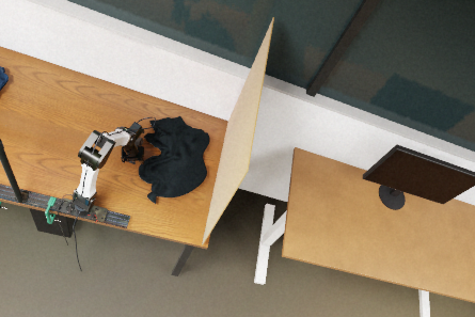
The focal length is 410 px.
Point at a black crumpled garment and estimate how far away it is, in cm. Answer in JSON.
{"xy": [185, 168], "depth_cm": 215.8}
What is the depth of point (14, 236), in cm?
241.8
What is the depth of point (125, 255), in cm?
260.8
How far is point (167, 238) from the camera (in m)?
2.00
